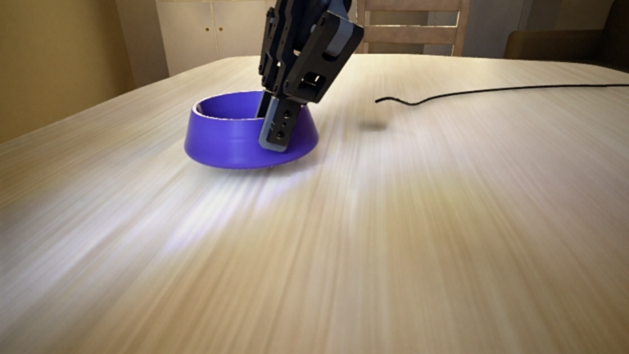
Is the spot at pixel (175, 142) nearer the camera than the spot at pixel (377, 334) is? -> no
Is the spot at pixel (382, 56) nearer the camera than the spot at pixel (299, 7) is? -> no
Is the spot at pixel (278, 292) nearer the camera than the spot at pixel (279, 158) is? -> yes
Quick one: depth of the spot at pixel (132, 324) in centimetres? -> ~17.2 cm
